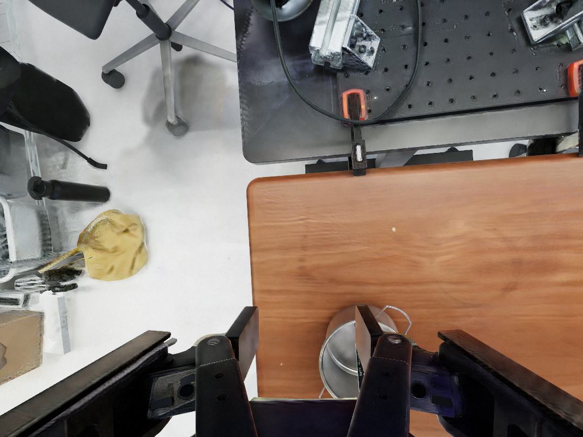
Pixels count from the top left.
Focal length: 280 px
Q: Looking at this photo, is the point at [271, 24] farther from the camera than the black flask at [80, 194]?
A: no
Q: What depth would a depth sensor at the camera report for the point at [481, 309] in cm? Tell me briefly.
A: 32.4 cm or so.
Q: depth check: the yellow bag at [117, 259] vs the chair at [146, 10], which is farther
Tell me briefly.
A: Probably the yellow bag.
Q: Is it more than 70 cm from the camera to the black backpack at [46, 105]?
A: yes
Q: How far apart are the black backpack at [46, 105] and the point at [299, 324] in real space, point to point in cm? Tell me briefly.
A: It comes to 136.0 cm.
